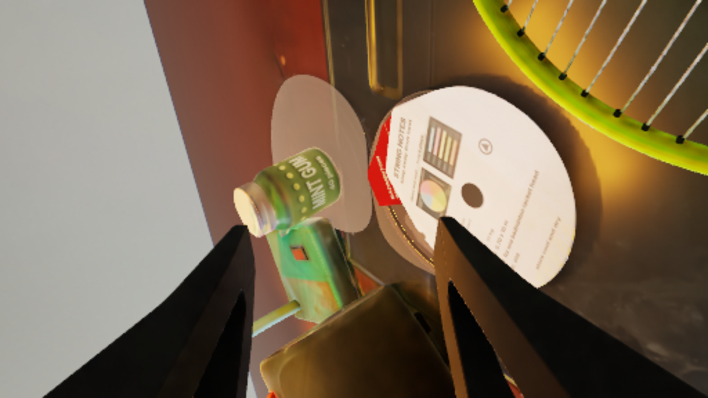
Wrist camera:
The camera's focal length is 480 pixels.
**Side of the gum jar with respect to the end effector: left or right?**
left

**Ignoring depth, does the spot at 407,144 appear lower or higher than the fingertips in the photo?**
higher

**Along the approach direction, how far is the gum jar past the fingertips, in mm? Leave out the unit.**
184

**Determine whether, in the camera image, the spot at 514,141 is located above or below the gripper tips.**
above

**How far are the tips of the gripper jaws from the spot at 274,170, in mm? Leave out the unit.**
247

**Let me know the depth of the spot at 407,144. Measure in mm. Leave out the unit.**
285

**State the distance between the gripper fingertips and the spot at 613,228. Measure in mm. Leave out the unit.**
156

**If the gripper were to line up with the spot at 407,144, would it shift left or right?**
right

